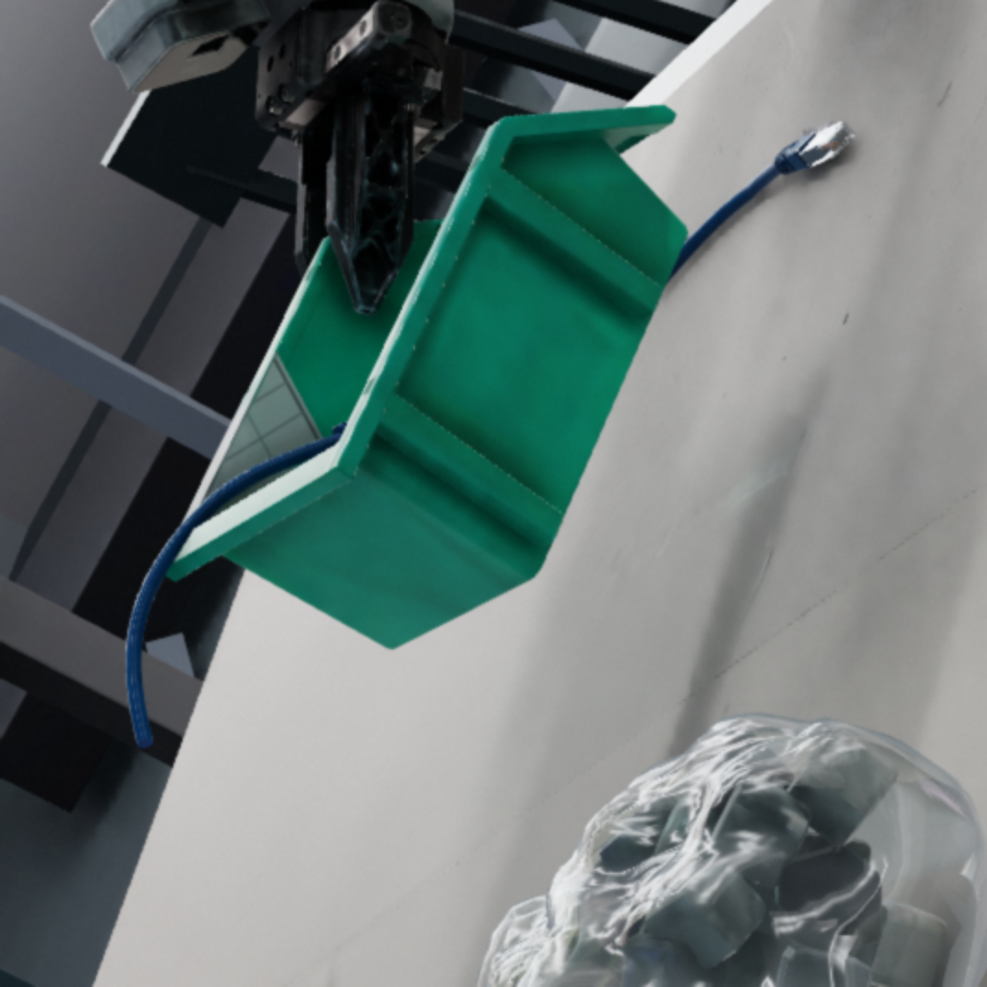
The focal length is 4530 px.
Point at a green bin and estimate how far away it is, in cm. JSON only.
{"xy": [550, 356], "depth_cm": 140.3}
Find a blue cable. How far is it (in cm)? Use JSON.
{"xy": [229, 491], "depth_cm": 143.8}
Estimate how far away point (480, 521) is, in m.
1.372
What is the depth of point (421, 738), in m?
1.661
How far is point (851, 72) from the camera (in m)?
1.603
